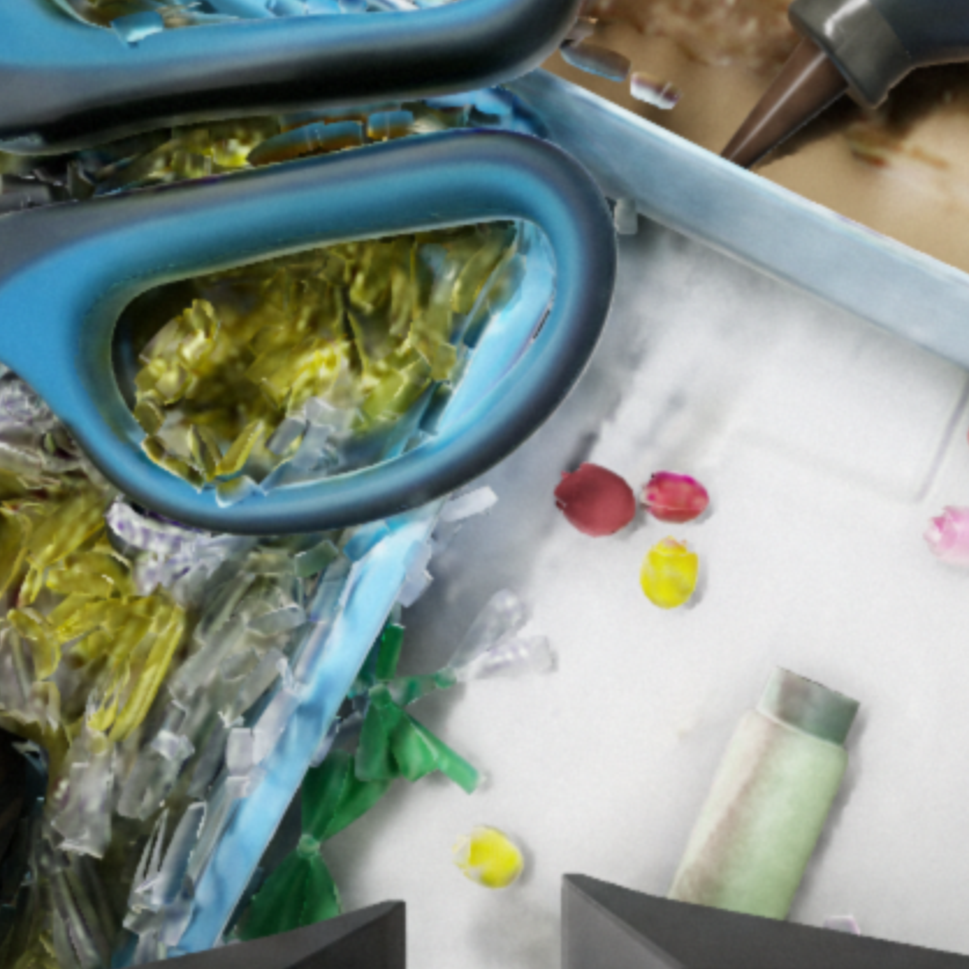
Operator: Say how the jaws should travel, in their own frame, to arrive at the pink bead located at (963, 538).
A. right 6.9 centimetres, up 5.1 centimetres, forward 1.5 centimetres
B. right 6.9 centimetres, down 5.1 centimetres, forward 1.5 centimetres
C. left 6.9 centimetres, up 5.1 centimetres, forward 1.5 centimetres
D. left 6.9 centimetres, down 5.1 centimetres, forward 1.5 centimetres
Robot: A.
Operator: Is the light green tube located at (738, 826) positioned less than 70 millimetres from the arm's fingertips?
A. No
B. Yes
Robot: B.
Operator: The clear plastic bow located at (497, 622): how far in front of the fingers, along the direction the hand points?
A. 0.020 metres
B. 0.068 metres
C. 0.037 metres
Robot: A.
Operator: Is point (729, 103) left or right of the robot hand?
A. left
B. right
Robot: B.
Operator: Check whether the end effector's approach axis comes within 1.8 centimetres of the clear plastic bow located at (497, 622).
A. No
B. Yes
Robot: A.
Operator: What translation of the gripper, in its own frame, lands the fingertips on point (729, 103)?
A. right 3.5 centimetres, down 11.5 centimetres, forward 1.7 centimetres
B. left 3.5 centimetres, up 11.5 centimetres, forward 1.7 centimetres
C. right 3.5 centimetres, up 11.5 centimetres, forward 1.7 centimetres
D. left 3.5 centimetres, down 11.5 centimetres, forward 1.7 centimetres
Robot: C.
